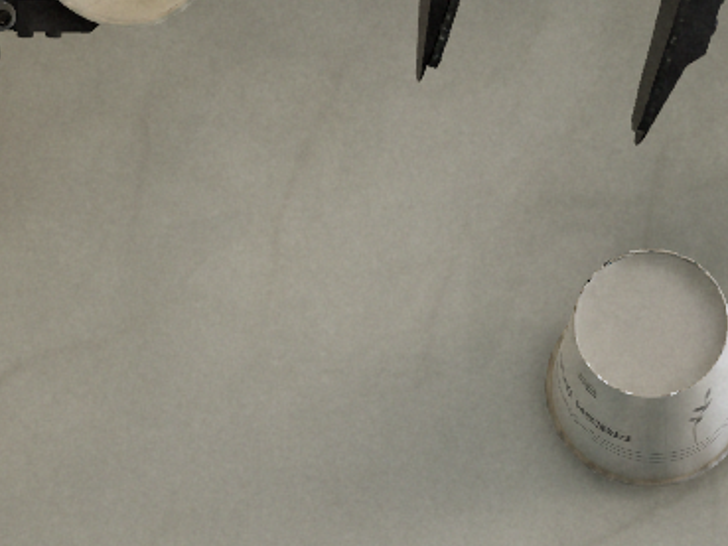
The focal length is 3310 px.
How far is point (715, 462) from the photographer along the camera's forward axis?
1182 millimetres

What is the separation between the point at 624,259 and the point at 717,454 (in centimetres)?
9.7

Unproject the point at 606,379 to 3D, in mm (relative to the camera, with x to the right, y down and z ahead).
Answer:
(82, 36, 1115)

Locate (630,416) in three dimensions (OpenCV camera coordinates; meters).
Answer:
(0.091, 0.049, 1.127)

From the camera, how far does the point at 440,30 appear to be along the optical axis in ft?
3.412

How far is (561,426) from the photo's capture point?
1190mm

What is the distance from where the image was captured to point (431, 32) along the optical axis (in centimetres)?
104.3

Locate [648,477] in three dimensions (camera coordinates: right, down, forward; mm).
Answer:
(101, 73, 1180)

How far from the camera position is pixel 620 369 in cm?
111.6

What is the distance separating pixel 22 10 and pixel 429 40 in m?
0.142

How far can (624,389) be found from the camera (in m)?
1.114

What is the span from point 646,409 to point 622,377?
14 mm

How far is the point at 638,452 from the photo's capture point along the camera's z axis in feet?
3.795

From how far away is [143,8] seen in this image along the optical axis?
109.7cm

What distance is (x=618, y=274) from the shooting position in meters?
1.126
